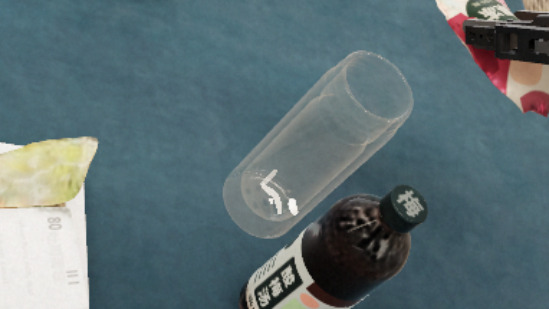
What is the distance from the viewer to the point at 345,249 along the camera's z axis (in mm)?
733

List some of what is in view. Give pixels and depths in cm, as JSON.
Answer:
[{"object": "clear cup", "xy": [262, 199], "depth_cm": 84.7}, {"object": "dark bottle", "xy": [299, 276], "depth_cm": 77.1}]

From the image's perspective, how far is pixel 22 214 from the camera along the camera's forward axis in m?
0.746

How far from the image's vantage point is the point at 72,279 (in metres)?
0.741

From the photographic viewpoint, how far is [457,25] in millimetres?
844

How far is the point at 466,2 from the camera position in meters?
0.857
